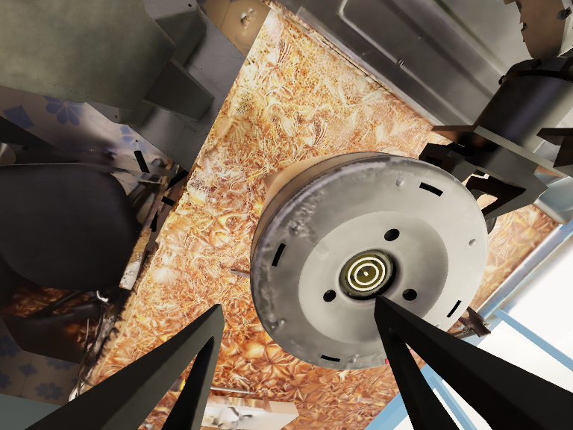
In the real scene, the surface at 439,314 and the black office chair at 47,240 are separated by 98.2 cm, point to point.
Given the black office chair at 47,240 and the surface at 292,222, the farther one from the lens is the black office chair at 47,240.
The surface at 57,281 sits 71.5 cm from the camera.
